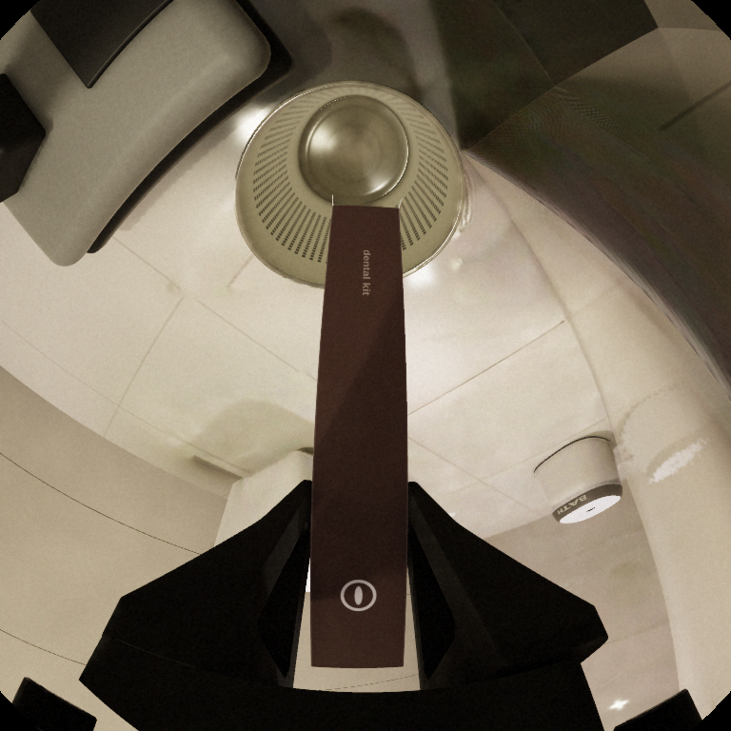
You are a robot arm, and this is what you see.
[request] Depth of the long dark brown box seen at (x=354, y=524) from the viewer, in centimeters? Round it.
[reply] 10 cm
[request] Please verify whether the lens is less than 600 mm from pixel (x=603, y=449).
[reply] No
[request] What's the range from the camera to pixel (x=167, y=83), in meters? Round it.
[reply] 0.23 m
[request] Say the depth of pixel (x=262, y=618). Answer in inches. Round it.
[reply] 3 in
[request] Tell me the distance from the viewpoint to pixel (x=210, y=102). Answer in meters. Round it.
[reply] 0.27 m
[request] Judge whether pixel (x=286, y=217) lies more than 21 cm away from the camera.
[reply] Yes
